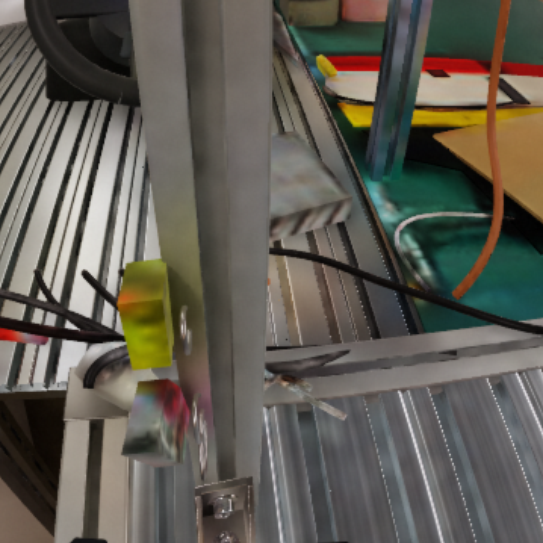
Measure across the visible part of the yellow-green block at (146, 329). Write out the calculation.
Actual size ≈ 3.2 cm
Edge pixels: (139, 261), (150, 368)
Size in pixels = √((150 − 139)² + (368 − 261)²) = 108 px
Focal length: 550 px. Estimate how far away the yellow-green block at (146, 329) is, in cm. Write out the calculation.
Depth = focal length × actual size ÷ size in pixels = 550 × 3.2 ÷ 108 = 16.3 cm
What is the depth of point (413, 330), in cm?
40.4
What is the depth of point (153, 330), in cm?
14.7
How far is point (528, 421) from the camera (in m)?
0.283
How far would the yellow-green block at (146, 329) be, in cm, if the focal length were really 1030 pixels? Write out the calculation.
Depth = focal length × actual size ÷ size in pixels = 1030 × 3.2 ÷ 108 = 30.5 cm
